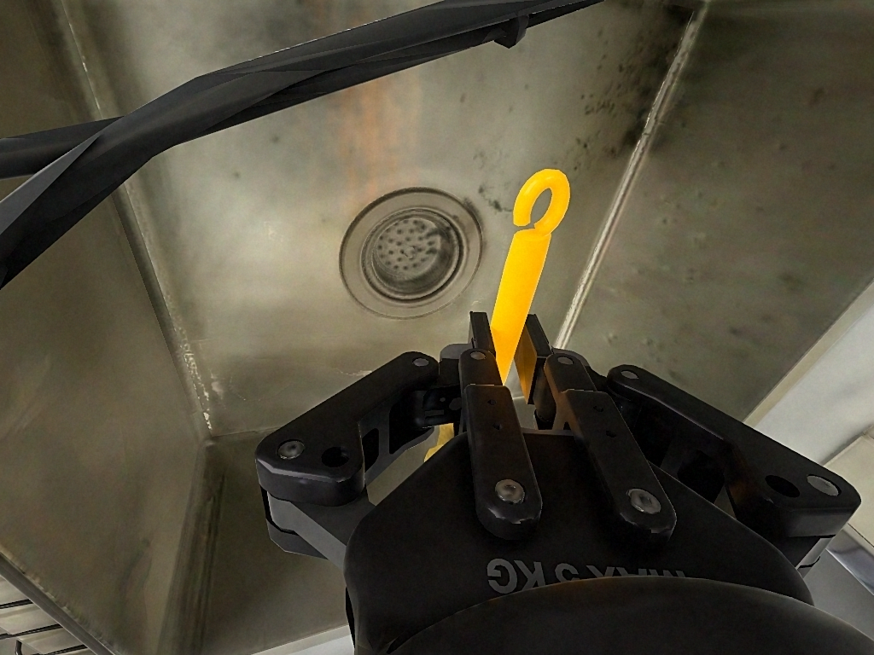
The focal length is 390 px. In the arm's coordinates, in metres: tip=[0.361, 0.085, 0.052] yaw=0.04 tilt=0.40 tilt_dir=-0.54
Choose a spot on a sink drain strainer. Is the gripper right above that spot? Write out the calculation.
Sink drain strainer: at (419, 263)
Going straight down, the gripper lands at: (414, 205)
Error right in the image: about 0.013 m
Error up in the image: about -0.062 m
Image right, in the arm's axes = (cos(yaw), sin(yaw)) = (cos(0.04), sin(0.04)) = (0.999, 0.040)
Image up, in the arm's axes = (-sin(yaw), cos(yaw)) = (-0.040, 0.999)
Move = error right * image right + error up * image up = 0.013 * (0.999, 0.040) + (-0.062) * (-0.040, 0.999) = (0.015, -0.061) m
Goal = tip + move = (0.361, 0.085) + (0.015, -0.061) = (0.376, 0.024) m
Length of the move = sqrt(0.015^2 + (-0.061)^2) = 0.063 m
Lined up (within 0.02 m)? 0.063 >= 0.02, so no
